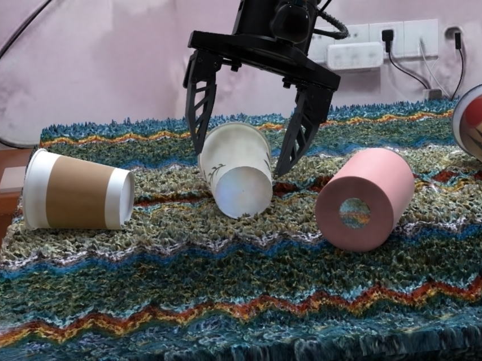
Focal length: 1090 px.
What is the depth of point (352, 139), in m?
1.25
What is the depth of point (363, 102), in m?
2.69
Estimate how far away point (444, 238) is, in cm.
92.3
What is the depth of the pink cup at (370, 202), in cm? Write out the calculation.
Physical span: about 6.5 cm
Opposite edges: (332, 177), (398, 220)
Span in the image = sqrt((398 - 332)^2 + (220 - 177)^2) = 79 px
Distance from the camera = focal length * physical span / span in the image = 1090 * 6.5 / 79 = 89.7 cm
